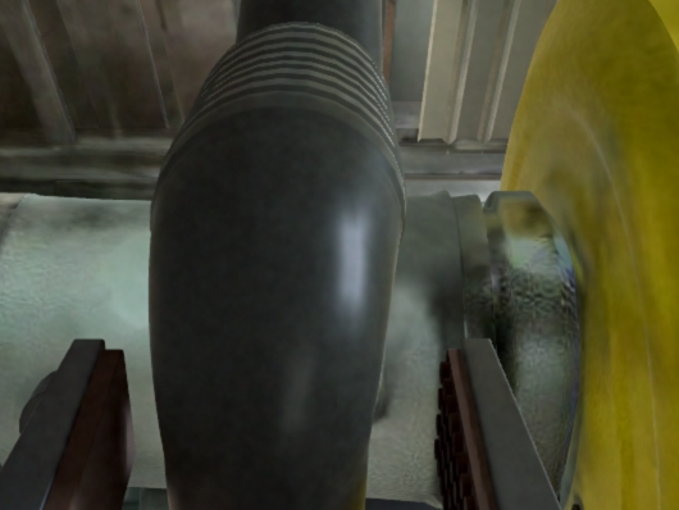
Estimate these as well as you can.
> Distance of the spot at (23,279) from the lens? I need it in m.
approximately 0.308 metres
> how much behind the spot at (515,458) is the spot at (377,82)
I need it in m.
approximately 0.057 metres
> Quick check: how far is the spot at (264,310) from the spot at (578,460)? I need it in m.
approximately 0.211 metres
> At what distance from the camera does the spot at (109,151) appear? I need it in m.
approximately 1.782 metres
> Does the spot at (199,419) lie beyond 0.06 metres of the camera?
yes
